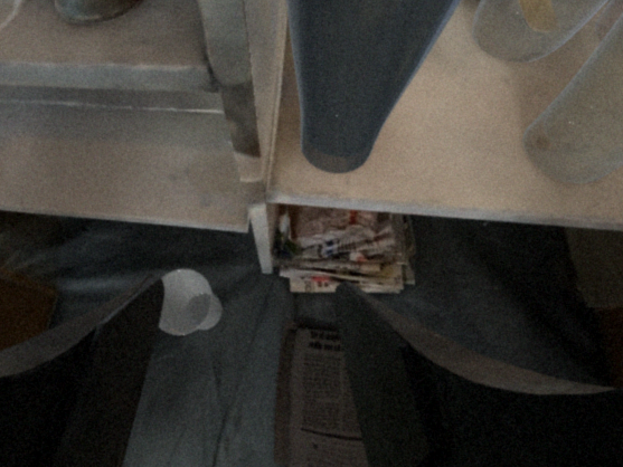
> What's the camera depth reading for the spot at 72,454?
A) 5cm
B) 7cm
B)
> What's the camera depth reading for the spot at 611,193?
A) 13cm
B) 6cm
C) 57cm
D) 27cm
D)
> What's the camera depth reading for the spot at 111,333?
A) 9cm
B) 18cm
A)
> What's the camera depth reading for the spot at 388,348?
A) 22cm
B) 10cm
B)
